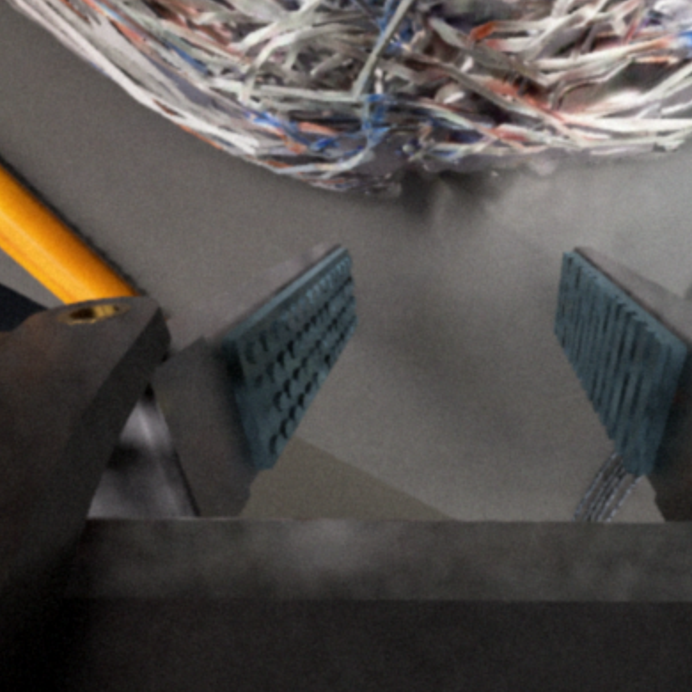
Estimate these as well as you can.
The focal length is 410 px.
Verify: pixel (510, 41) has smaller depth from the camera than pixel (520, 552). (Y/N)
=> N
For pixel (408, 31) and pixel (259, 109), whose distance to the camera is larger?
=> pixel (259, 109)
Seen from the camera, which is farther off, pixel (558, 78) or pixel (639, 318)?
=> pixel (558, 78)
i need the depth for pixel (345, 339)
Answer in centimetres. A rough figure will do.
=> about 10 cm
